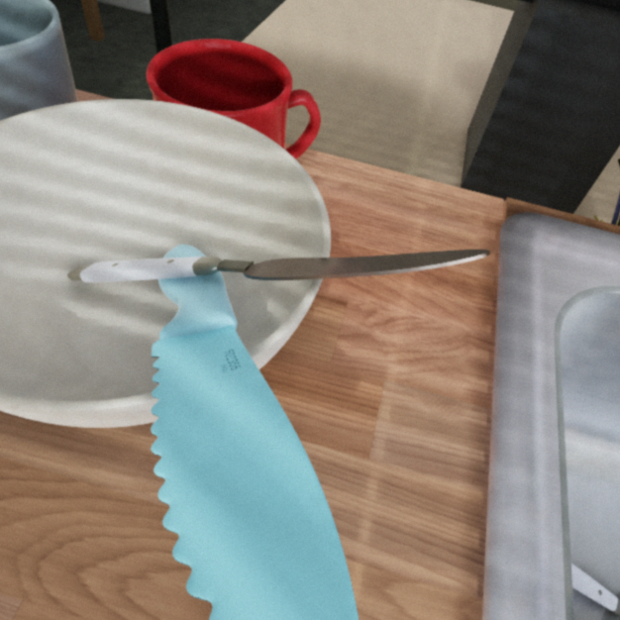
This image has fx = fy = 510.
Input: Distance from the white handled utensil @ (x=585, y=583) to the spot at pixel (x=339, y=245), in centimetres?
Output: 32.8
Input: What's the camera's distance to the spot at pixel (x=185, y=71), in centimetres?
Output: 36.6
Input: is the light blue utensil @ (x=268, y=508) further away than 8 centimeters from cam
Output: yes
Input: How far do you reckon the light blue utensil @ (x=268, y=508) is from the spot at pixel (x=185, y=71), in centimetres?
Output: 33.9
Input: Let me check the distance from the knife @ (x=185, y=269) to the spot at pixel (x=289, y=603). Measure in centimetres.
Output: 18.4
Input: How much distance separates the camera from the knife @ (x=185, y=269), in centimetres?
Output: 25.1
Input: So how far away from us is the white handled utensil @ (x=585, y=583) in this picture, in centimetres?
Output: 38.6
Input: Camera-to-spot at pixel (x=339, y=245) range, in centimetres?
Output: 35.9
